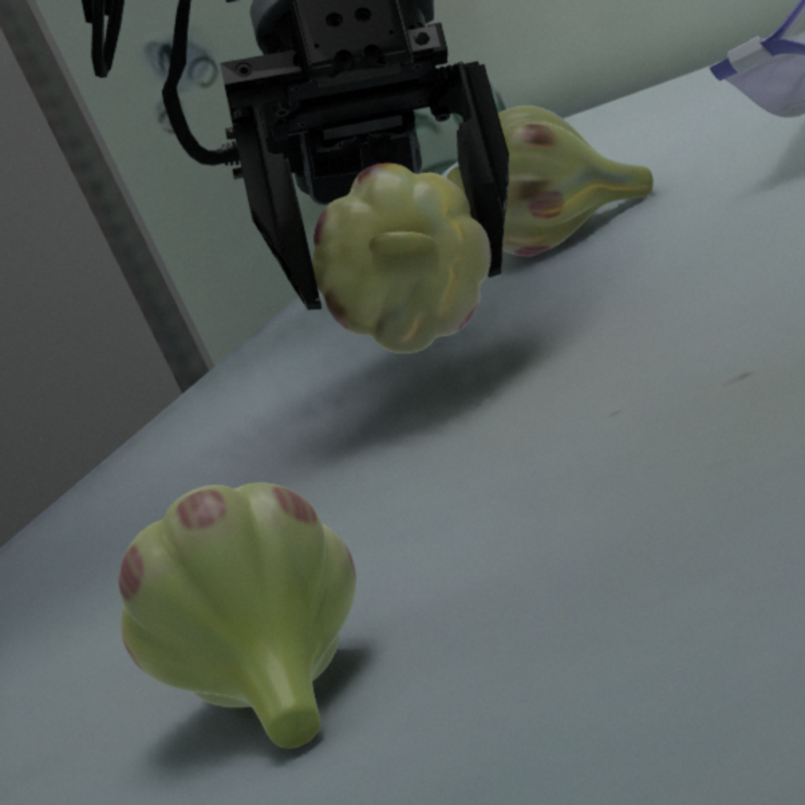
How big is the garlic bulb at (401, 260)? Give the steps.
Physical size ≈ 6.2 cm
Opposite edges: (357, 176), (440, 336)
Size in pixels = √((440 − 357)² + (336 − 176)²) = 180 px
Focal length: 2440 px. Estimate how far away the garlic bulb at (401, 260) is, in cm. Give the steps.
Distance = focal length × physical size ÷ size in pixels = 2440 × 6.2 ÷ 180 = 84.0 cm
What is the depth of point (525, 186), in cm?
100.9
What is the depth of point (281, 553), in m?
0.608
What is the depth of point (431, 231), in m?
0.826
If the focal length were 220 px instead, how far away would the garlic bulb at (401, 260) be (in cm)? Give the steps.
Distance = focal length × physical size ÷ size in pixels = 220 × 6.2 ÷ 180 = 7.6 cm
